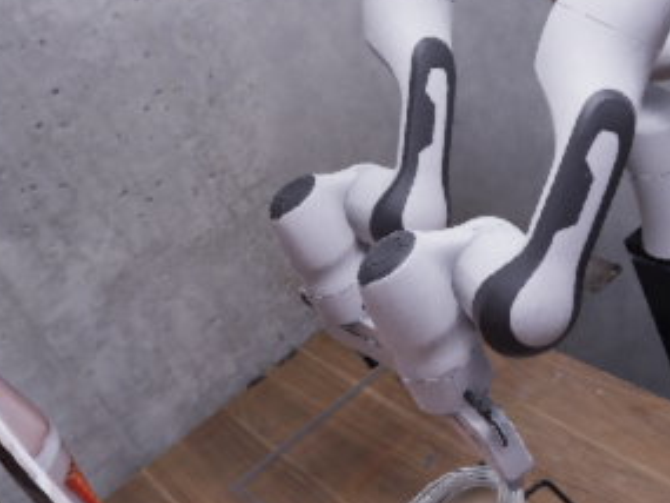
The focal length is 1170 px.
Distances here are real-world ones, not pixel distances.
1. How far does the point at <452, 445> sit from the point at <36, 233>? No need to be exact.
0.7 m
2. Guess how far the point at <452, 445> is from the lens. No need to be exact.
1.7 m
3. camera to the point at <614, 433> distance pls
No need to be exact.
1.5 m
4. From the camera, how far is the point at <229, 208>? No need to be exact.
2.0 m
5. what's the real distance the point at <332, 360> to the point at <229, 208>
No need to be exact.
0.3 m
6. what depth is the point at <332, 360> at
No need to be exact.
2.0 m
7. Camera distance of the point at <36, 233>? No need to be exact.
1.9 m
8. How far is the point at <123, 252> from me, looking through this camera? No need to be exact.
1.9 m
